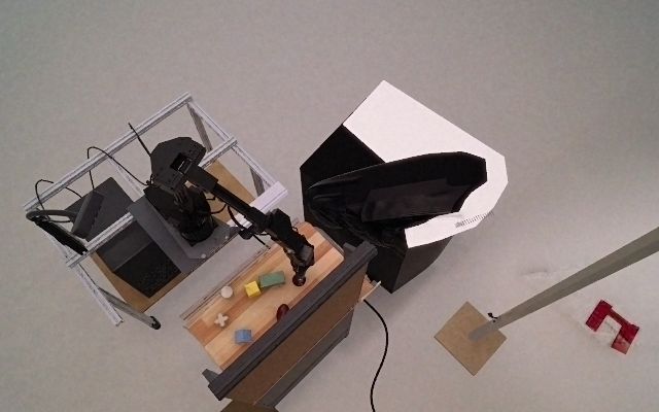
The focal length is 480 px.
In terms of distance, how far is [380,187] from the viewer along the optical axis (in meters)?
1.326

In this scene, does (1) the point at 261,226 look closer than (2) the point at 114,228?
Yes

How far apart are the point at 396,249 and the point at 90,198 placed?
818 mm

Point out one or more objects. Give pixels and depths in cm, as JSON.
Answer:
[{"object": "green arch block", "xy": [279, 279], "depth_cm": 116.5}, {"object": "black jacket", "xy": [395, 196], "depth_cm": 130.3}]

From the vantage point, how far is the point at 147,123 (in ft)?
4.473

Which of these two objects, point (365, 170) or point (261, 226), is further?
point (365, 170)

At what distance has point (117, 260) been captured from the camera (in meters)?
1.277

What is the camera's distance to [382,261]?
1.530 m

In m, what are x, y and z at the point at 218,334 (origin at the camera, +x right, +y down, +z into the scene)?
(-0.264, 0.306, 1.138)

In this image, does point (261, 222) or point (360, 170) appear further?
point (360, 170)

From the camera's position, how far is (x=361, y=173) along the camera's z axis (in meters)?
1.350

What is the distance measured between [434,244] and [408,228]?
23.6 cm

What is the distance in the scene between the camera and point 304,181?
1.434 m

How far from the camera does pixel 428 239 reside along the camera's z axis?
4.247 ft

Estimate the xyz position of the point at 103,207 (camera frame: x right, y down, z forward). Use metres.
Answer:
(-0.635, 0.004, 1.339)

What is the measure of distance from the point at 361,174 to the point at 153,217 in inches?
22.42

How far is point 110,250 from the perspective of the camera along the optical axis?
1288mm

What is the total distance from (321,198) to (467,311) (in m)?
0.744
